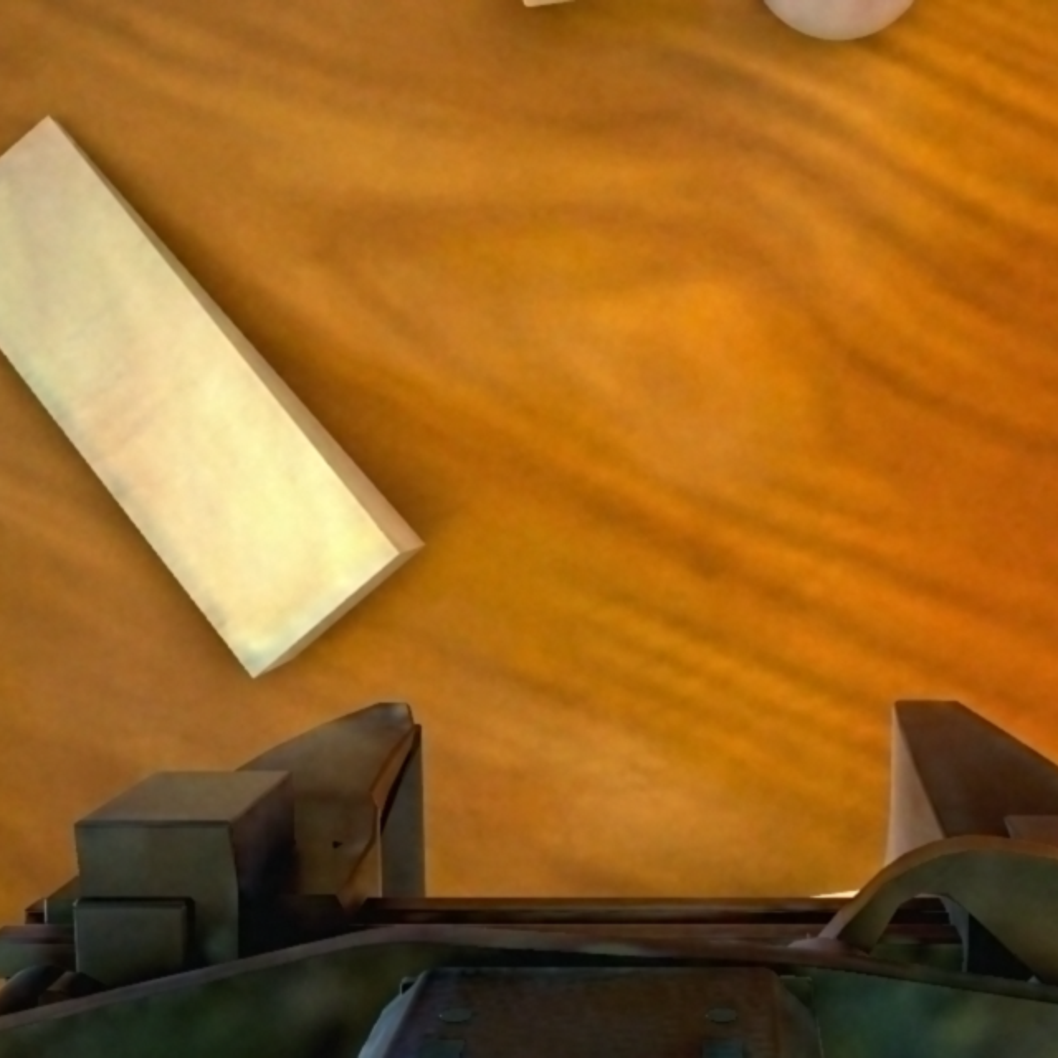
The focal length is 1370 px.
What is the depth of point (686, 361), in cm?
22.4
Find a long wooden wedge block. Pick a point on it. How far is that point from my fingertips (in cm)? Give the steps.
Where the fingertips would meet: pixel (657, 821), depth: about 15.6 cm
Long wooden wedge block: pixel (116, 359), depth: about 21.3 cm
Ahead = object depth - fingertip depth = 21.3 - 15.6 = 5.7 cm
Right of the fingertips: about -8.7 cm
Down from the fingertips: about -6.0 cm
Distance = sqrt(ahead^2 + right^2 + down^2) = sqrt(5.7^2 + (-8.7)^2 + (-6.0)^2) = 12.0 cm
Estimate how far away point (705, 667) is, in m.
0.226
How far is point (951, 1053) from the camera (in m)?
0.091
